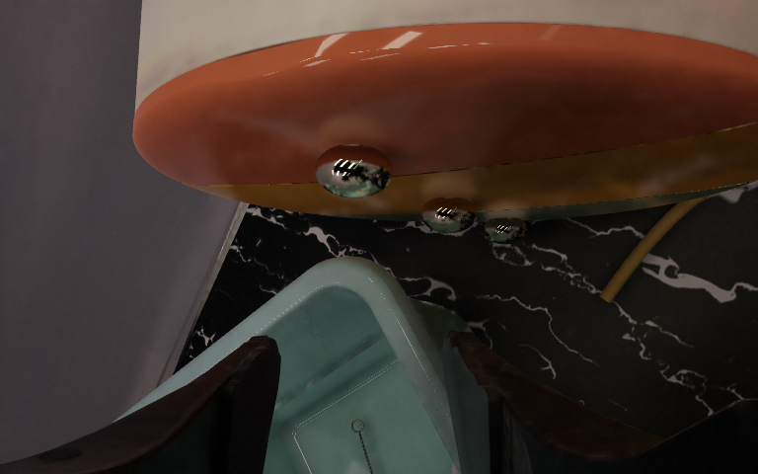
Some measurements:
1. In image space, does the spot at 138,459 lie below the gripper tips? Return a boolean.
True.
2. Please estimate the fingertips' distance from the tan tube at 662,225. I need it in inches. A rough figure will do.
That's about 9 in.
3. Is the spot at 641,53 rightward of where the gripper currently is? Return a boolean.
true
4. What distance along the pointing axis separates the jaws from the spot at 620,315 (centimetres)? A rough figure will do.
About 11 cm.
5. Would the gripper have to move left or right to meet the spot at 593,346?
Confirmed: right.
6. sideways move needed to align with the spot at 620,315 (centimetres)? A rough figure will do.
It comes to 14 cm to the right.
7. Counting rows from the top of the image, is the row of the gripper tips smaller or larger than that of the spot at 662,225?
The row number is larger for the gripper tips.
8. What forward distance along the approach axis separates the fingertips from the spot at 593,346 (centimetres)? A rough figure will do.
It's 10 cm.
